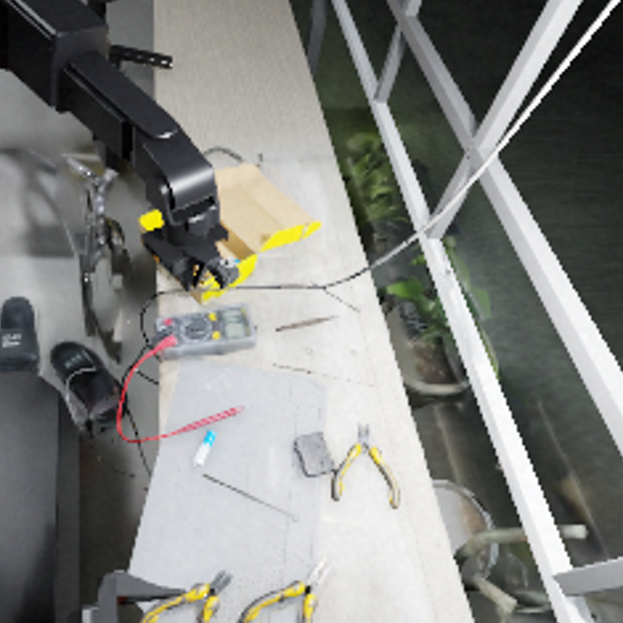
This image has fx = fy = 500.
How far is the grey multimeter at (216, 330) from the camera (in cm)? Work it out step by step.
True span ≈ 13.7 cm
Endpoints: (167, 334), (257, 327)
Apparent span = √((257 - 167)² + (334 - 327)²) = 90 px
Distance = focal length × true span / apparent span = 500 × 13.7 / 90 = 76.1 cm
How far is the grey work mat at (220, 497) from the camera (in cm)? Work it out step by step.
True span ≈ 23.2 cm
Endpoints: (151, 480), (320, 522)
Apparent span = √((320 - 151)² + (522 - 480)²) = 174 px
Distance = focal length × true span / apparent span = 500 × 23.2 / 174 = 66.7 cm
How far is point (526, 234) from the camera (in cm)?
62.1
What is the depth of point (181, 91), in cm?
115.5
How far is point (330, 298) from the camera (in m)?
0.88
